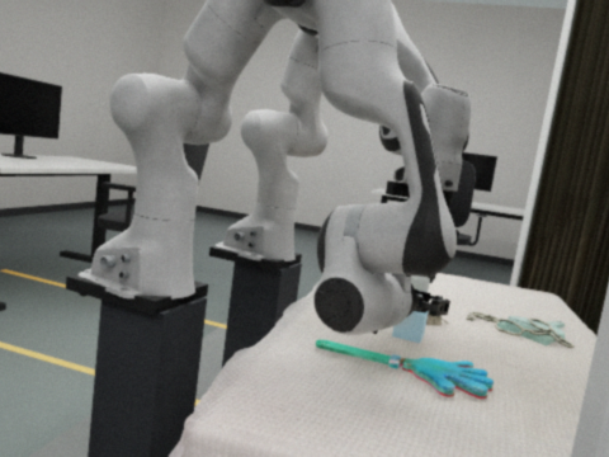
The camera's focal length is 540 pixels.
Based on this photo, what's the distance between the hand clapper at pixel (x=444, y=370) and the spot at pixel (x=152, y=250) (millimetres)? Tell me briefly. roughly 525 millimeters
Which of these is closer to the viewer: the hand clapper at pixel (x=444, y=370) or the spot at pixel (x=102, y=357)? Reply in plain English. The hand clapper at pixel (x=444, y=370), by the look of it.
Determine whether the spot at pixel (x=152, y=250) or the spot at pixel (x=70, y=387) is closer to the camera. Tell me briefly. The spot at pixel (x=152, y=250).
What is the distance between the camera and the beige twisted cord at pixel (x=543, y=333) (millimetres)? Answer in a sentence. It's roughly 1075 millimeters from the lens.
I'd like the distance from the camera to the spot at pixel (x=99, y=399). (in millimetres) Answer in a sentence. It's 999 millimeters away.
Please report the distance between the lens and the spot at pixel (x=198, y=67). (in millimetres) Answer in a sentence. I'd say 886 millimeters.
